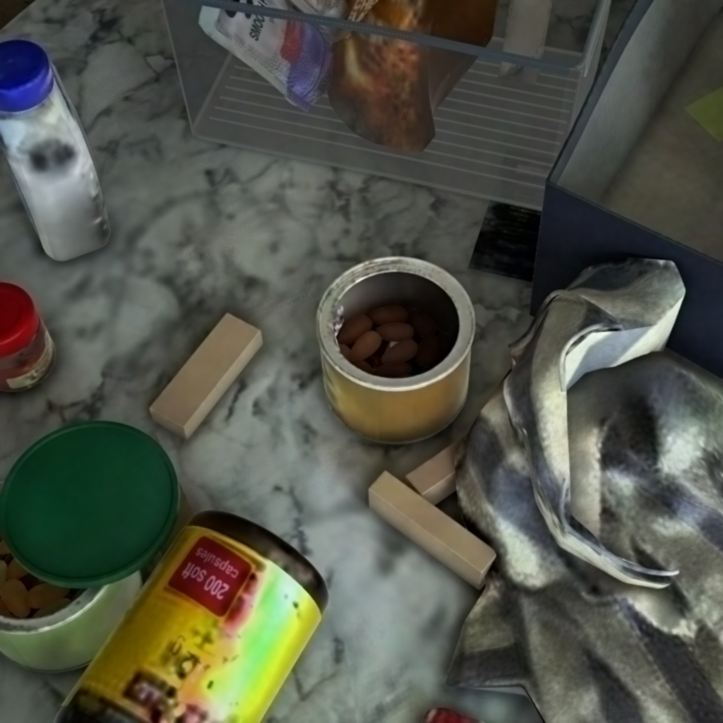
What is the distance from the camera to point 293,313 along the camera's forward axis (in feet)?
2.449

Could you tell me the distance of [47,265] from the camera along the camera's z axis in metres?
0.771

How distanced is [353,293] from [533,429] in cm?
14.7

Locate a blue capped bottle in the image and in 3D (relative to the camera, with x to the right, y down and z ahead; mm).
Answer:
[60,144], at (-168, -121, 694)

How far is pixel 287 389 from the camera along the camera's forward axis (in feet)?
2.356

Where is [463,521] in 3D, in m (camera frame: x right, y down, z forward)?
(0.055, 0.086, 0.671)

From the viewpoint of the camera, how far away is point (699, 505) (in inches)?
24.37

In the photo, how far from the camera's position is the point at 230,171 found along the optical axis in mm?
807

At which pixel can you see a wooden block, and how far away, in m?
[410, 506], 0.649 m

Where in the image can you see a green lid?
[92,510]

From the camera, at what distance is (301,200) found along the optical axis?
793mm

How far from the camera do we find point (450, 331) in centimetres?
72.1

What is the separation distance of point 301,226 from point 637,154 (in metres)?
0.222

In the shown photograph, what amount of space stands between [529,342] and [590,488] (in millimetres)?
87

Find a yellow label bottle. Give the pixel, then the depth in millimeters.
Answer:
(218,652), 556 millimeters

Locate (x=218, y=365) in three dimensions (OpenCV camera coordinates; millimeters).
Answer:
(-82, 2, 710)

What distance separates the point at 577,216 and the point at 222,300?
0.746ft

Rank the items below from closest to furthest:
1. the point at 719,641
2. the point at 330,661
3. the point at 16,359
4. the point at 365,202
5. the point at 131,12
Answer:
the point at 719,641 → the point at 330,661 → the point at 16,359 → the point at 365,202 → the point at 131,12

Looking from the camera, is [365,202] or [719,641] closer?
[719,641]

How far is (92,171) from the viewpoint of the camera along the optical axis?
72.4cm

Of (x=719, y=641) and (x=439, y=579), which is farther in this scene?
(x=439, y=579)
